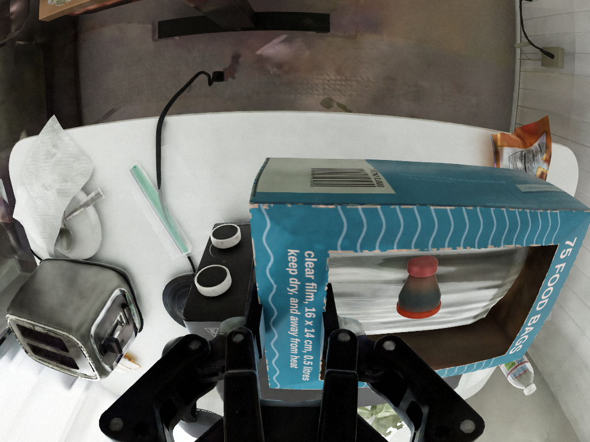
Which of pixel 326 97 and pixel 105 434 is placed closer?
pixel 105 434

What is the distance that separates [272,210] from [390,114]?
1.13m

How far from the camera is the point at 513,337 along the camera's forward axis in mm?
187

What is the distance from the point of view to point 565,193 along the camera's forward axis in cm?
13.7

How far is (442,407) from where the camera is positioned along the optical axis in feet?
0.27

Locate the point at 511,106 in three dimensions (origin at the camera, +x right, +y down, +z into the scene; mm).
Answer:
(976, -518, 1052)

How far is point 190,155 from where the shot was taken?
0.43m

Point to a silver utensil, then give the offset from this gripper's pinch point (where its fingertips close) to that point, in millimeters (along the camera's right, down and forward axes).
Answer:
(85, 202), offset (-361, -72, 272)

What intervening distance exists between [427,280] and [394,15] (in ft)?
3.84

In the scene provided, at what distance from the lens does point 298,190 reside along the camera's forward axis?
132 millimetres

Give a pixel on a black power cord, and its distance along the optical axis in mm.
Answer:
(218,75), 658 mm

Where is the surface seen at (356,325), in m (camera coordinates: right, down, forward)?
(0.028, 0.048, 0.131)

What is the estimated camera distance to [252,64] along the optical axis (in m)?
1.02

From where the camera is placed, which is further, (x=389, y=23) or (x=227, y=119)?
(x=389, y=23)

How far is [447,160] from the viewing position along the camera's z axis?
0.43 meters

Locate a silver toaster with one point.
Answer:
(52,328)

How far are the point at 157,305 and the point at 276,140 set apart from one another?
0.41 metres

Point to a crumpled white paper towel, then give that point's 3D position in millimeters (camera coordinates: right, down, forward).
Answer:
[57, 166], at (-420, -96, 414)

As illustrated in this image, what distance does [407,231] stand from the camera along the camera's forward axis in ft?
0.39

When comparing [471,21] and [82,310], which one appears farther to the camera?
[471,21]

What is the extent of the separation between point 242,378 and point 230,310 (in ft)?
0.73
